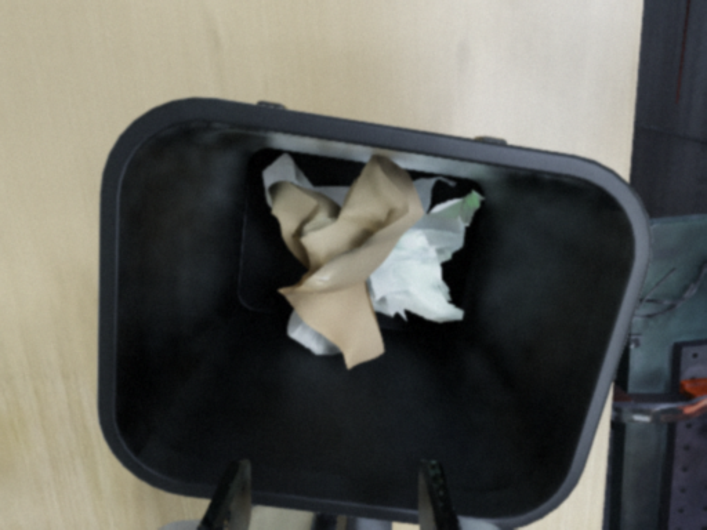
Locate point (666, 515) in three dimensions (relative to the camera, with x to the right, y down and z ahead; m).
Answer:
(0.326, 0.261, 0.495)

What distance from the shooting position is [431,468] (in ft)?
0.48

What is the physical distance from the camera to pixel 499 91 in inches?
11.85

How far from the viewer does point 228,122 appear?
0.15 m

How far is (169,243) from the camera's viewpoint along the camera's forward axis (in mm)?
206

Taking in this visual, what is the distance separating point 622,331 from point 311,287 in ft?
0.46

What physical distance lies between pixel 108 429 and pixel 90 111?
0.707ft

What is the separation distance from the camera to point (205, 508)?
0.38m

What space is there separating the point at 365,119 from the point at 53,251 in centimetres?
23.1

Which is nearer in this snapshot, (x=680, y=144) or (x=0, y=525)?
(x=0, y=525)

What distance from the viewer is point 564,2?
0.945 ft

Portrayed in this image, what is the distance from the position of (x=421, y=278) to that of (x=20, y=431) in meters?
0.33

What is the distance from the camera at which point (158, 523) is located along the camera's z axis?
386mm

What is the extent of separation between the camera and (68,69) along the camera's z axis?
296 mm

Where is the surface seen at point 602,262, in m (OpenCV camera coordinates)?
(0.096, -0.001, 0.183)

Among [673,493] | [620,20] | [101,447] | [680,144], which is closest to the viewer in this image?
[620,20]

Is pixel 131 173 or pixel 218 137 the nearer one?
pixel 131 173

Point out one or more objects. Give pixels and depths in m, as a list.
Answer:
- brown crumpled paper (347, 260): 0.231 m
- white crumpled tissue (413, 276): 0.270 m
